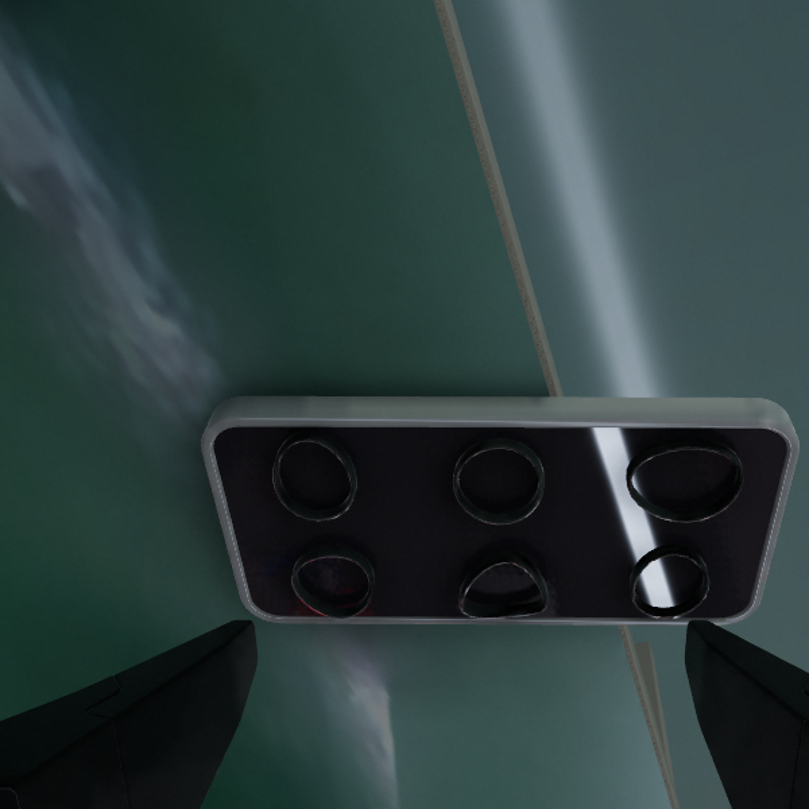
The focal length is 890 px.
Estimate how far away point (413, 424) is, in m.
0.231
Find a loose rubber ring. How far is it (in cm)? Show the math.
Position in the image: (514, 446)
Edge pixels: (453, 481), (544, 481)
Span in the image = 544 - 453 = 91 px
True span ~ 2.5 cm
Distance = focal length * true span / span in the image = 890 * 2.5 / 91 = 24.5 cm
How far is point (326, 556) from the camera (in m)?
0.256
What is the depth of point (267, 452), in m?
0.238
